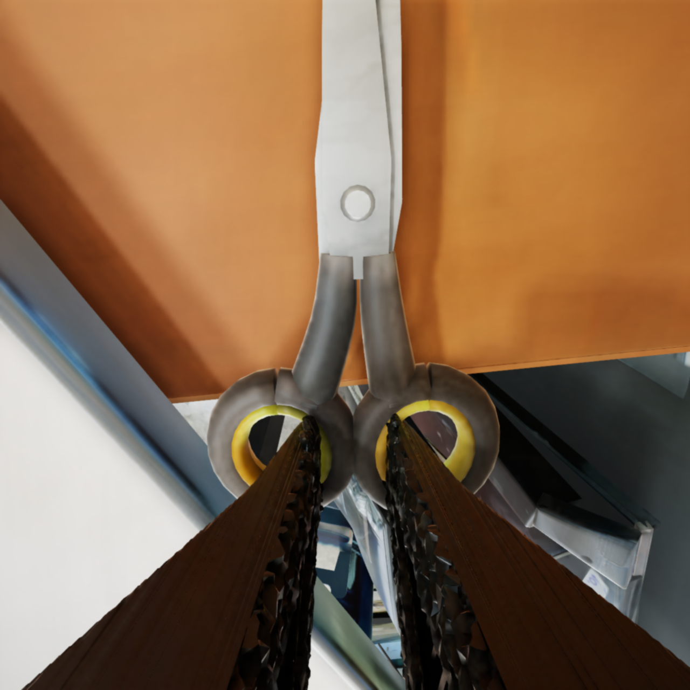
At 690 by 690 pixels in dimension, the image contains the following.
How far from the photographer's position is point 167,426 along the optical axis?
0.100 m

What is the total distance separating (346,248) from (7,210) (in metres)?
0.072

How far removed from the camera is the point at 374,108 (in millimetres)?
68

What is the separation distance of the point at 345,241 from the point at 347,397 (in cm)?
130.8

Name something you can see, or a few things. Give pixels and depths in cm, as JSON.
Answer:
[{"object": "scissors", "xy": [361, 73], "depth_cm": 6.6}]

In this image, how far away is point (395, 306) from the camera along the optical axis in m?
0.082

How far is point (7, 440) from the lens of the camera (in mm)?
96

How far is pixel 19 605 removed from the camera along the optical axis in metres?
0.121

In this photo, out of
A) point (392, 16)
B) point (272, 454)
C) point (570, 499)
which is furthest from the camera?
point (272, 454)

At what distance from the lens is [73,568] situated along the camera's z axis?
4.52 inches

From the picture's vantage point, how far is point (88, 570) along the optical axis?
0.378ft

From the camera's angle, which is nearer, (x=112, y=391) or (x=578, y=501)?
(x=112, y=391)

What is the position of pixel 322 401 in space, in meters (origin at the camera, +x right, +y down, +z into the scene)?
(-0.005, 0.013, 0.090)

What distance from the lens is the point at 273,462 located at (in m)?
0.074

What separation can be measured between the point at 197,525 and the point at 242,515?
5.5cm

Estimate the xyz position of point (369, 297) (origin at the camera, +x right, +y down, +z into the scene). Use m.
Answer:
(0.005, -0.009, 0.081)

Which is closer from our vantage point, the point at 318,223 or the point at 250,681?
the point at 250,681

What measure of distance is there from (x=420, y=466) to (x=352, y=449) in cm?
2.7
